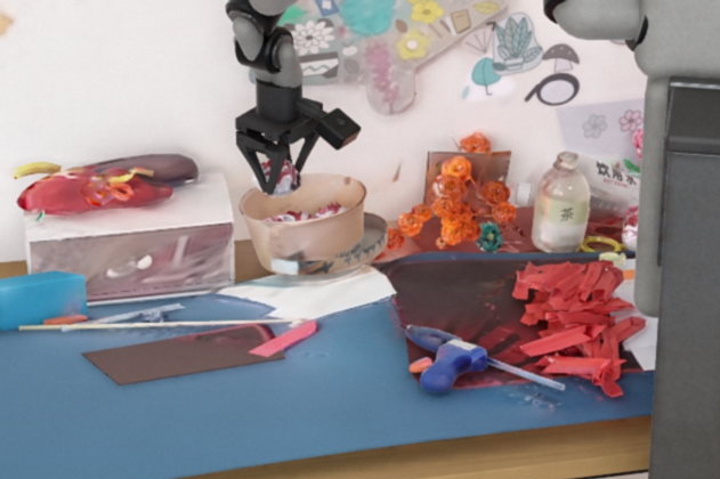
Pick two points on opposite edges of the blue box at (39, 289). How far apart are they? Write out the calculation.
Actual span: about 5.9 cm
Endpoints: (37, 272), (45, 320)
Apparent span = sqrt((45 - 37)^2 + (320 - 272)^2) = 49 px
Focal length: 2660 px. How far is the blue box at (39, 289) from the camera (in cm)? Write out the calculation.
Distance = focal length * actual span / apparent span = 2660 * 5.9 / 49 = 320.3 cm
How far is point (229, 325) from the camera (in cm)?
320.3
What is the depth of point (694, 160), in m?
2.68
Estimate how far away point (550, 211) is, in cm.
336.2
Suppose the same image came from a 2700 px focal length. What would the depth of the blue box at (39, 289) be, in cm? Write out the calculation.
Distance = focal length * actual span / apparent span = 2700 * 5.9 / 49 = 325.1 cm
